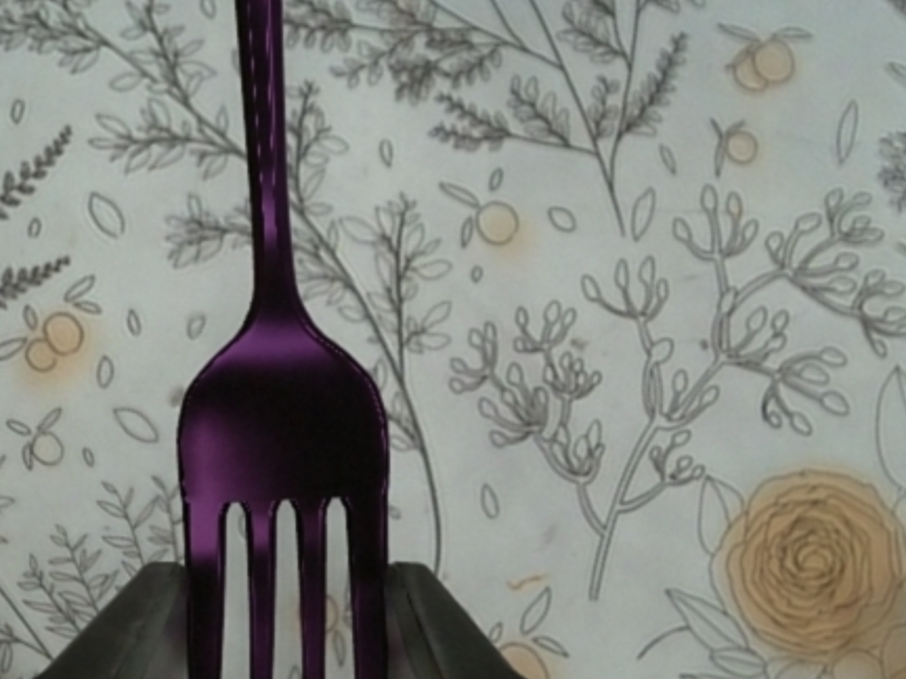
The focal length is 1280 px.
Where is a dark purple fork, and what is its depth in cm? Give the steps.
Location: (324, 405)
Edge pixels: (197, 374), (369, 374)
Span in pixels = 369 − 197 = 172 px
True span ≈ 2.0 cm
Depth = focal length × true span ÷ span in pixels = 1280 × 2.0 ÷ 172 = 14.9 cm
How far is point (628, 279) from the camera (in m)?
0.268
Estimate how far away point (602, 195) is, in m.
0.270
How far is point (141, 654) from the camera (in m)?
0.112
